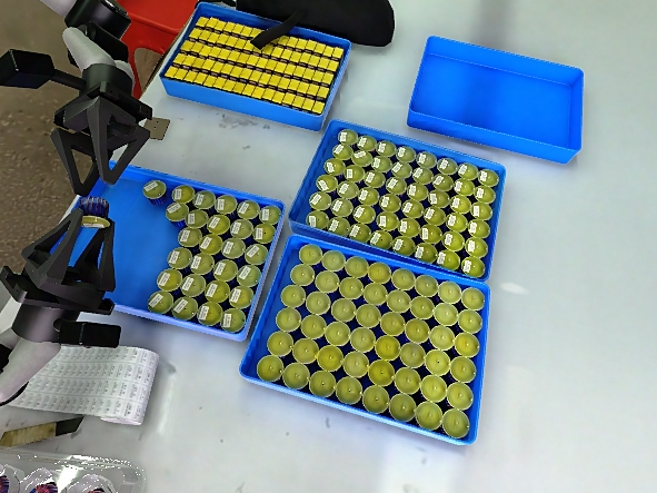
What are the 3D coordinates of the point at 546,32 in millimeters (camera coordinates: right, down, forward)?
(477, -466, 1018)

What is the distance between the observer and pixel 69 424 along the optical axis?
1.933 ft

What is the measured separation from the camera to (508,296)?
2.321ft

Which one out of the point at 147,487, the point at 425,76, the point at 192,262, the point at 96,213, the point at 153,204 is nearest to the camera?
the point at 96,213

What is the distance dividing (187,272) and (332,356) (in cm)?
26.0

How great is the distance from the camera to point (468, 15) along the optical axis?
1.04 m

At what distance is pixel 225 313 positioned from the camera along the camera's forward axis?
0.64 m

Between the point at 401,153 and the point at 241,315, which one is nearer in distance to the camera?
the point at 241,315

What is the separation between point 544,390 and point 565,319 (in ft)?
0.39

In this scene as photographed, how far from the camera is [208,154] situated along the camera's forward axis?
2.673ft

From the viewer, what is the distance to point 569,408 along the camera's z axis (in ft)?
2.06

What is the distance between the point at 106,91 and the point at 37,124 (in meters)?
1.57

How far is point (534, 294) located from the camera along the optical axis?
71.1 cm

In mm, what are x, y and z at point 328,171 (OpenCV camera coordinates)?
(0, -124, 771)

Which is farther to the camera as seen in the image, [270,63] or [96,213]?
[270,63]

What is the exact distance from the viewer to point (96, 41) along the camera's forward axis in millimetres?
562

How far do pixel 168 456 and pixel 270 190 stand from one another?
42.9cm
